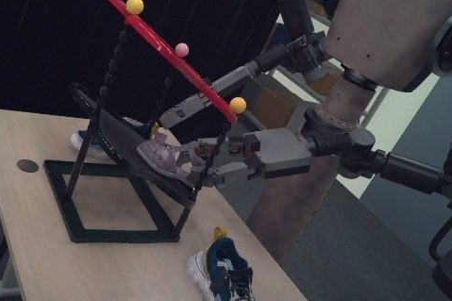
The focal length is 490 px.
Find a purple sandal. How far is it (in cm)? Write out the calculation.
Pixel: (165, 155)
Endpoints: (162, 174), (175, 146)
Size in the image = sqrt((175 - 162)^2 + (174 - 146)^2) = 31 px
Real size: about 6.7 cm
Distance = focal length * real size / size in the image = 490 * 6.7 / 31 = 105.9 cm
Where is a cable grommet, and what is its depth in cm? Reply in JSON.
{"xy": [23, 166], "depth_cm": 109.9}
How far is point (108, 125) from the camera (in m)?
1.008
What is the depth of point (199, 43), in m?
2.678
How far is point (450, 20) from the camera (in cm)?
102.7
